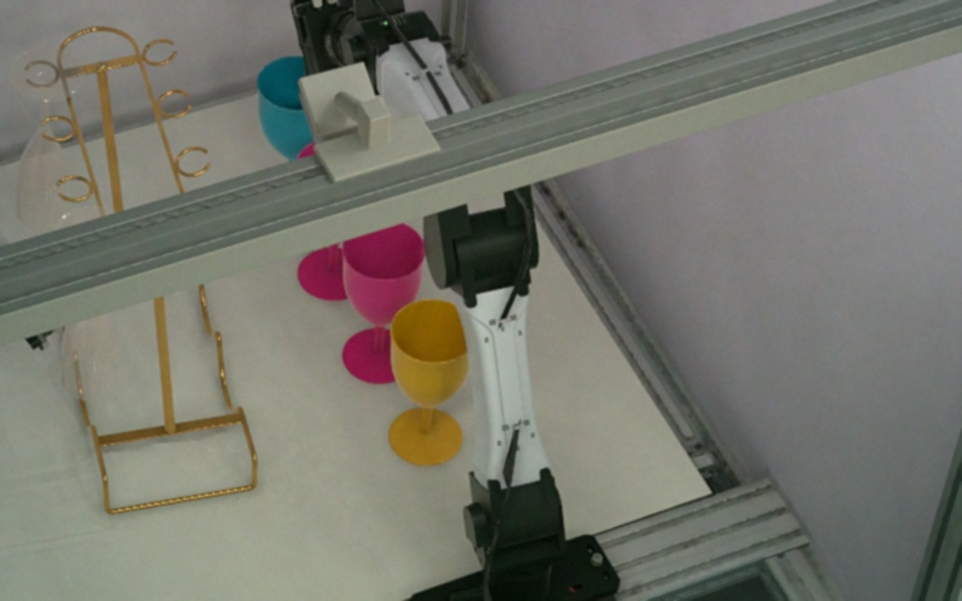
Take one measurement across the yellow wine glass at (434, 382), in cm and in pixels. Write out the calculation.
Physical span ~ 6.6 cm
Edges: (396, 381), (463, 383)
Span in the image = sqrt((463 - 396)**2 + (383 - 381)**2) = 67 px
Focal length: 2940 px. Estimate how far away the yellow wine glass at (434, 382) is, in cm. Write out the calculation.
Depth = focal length * physical span / span in the image = 2940 * 6.6 / 67 = 289.6 cm
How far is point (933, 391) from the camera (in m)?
2.595
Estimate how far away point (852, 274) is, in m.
2.677
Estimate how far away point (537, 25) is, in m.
3.231
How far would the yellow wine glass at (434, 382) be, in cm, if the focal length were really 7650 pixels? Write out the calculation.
Depth = focal length * physical span / span in the image = 7650 * 6.6 / 67 = 753.6 cm
